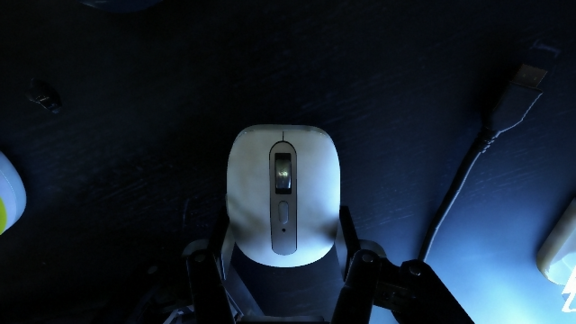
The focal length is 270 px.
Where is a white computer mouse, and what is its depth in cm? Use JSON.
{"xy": [291, 227], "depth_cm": 13.6}
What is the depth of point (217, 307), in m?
0.095
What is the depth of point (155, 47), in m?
0.138
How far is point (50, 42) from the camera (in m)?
0.137
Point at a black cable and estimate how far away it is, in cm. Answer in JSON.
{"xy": [516, 99], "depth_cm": 13.8}
